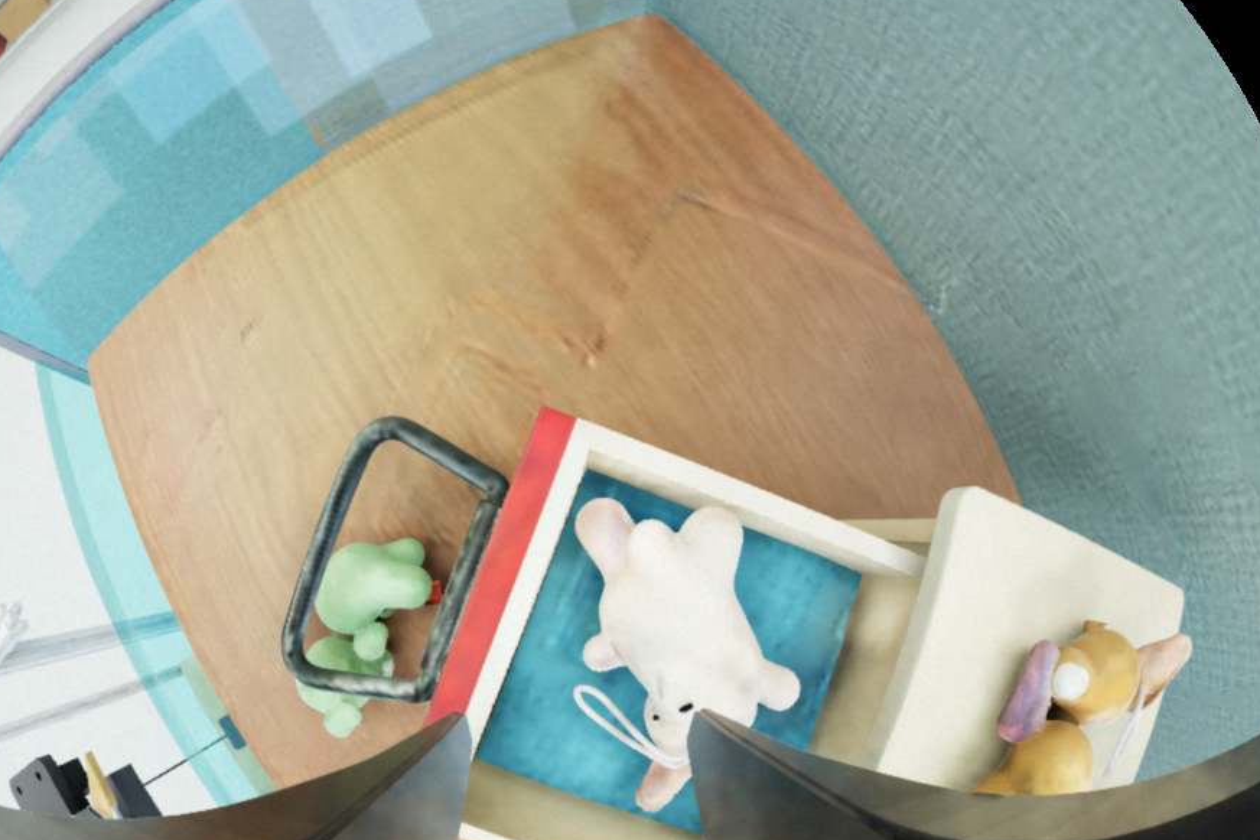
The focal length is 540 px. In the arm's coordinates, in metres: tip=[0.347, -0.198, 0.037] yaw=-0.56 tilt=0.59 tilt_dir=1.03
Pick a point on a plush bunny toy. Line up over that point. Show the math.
Plush bunny toy: pixel (690, 624)
Where the gripper would land: (576, 655)
Gap right in the picture ~ 0.028 m
Gap up in the picture ~ 0.016 m
Picture right, in the arm's axes = (cos(yaw), sin(yaw)) = (cos(-0.56), sin(-0.56)) = (0.847, -0.531)
Picture up, in the arm's axes = (-sin(yaw), cos(yaw)) = (0.531, 0.847)
Move = gap right * picture right + gap up * picture up = 0.028 * (0.847, -0.531) + 0.016 * (0.531, 0.847) = (0.032, -0.001) m
Target = tip + move = (0.347, -0.198) + (0.032, -0.001) = (0.379, -0.199) m
Distance to move = sqrt(0.032**2 + (-0.001)**2) = 0.032 m
Lined up already (within 0.02 m)? 0.032 >= 0.02, so no
